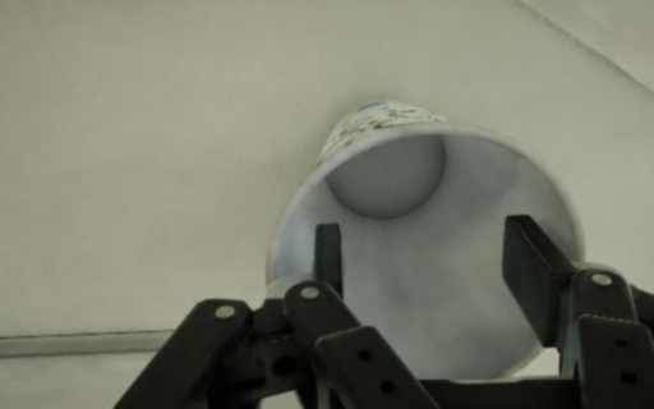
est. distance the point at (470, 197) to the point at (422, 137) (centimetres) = 3.8
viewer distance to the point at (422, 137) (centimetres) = 24.6
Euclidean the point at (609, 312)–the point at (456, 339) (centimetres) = 8.2
